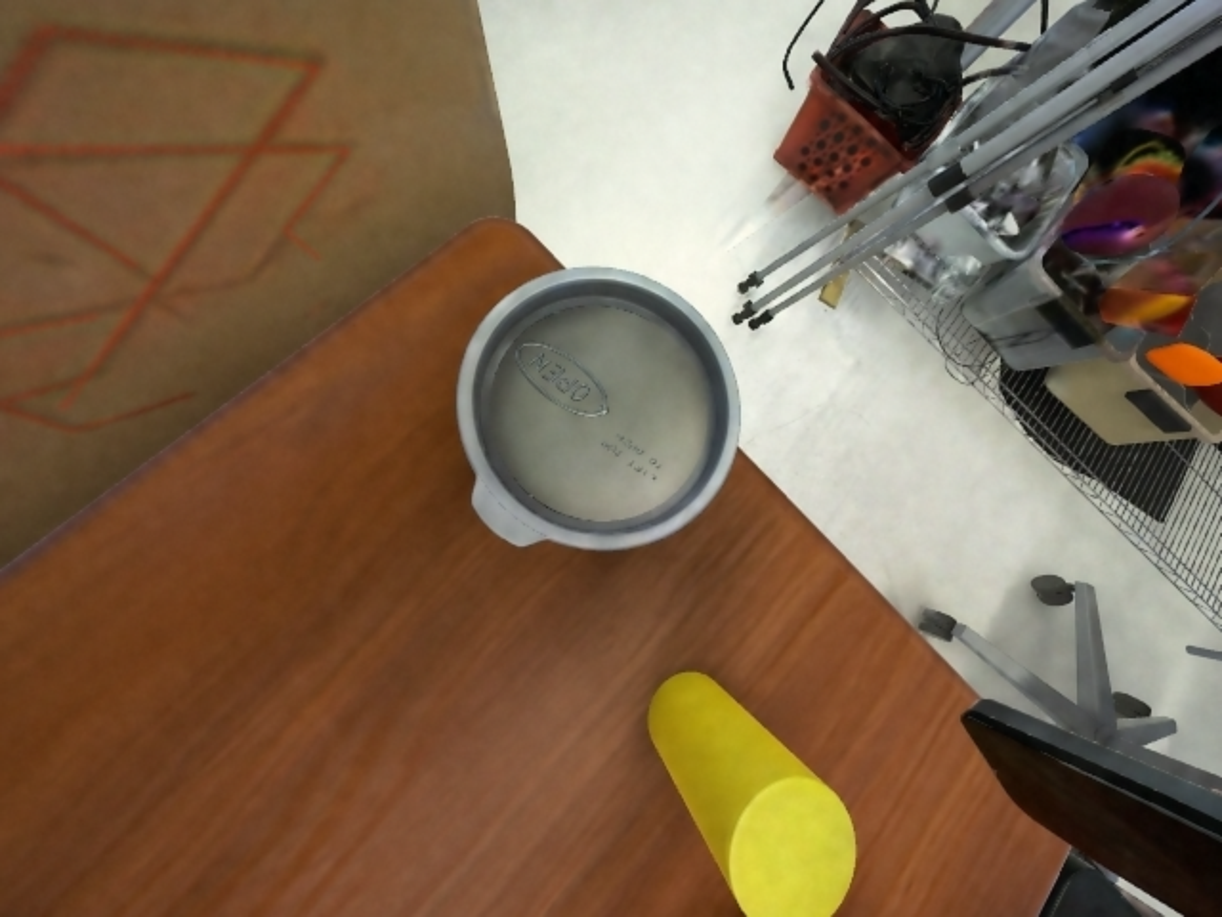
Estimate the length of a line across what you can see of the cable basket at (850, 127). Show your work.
Actual size ≈ 31.6 cm
Edges: (840, 26), (935, 141)
Size in the image = sqrt((935 - 840)^2 + (141 - 26)^2) = 149 px
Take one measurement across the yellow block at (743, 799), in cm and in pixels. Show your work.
Actual size ≈ 3.0 cm
Edges: (697, 824), (807, 766)
Size in the image = sqrt((807 - 697)^2 + (824 - 766)^2) = 124 px
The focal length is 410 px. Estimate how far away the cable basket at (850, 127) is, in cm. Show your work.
Depth = focal length * actual size / size in the image = 410 * 31.6 / 149 = 87.0 cm
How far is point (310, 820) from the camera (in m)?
0.120
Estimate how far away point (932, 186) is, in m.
0.616
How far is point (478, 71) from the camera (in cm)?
14.6
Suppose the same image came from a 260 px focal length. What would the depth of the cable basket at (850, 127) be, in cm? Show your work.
Depth = focal length * actual size / size in the image = 260 * 31.6 / 149 = 55.1 cm
